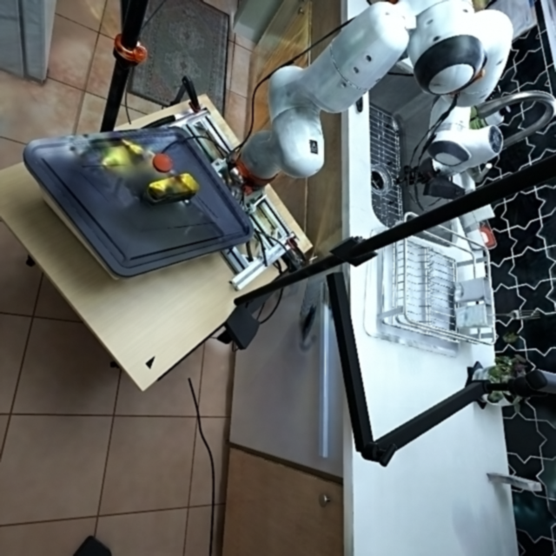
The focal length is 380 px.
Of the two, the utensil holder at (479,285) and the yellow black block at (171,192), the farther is the utensil holder.
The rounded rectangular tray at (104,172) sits 0.802 m from the camera.
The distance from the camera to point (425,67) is 0.623 m.
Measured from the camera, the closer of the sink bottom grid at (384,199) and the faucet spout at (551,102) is the faucet spout.
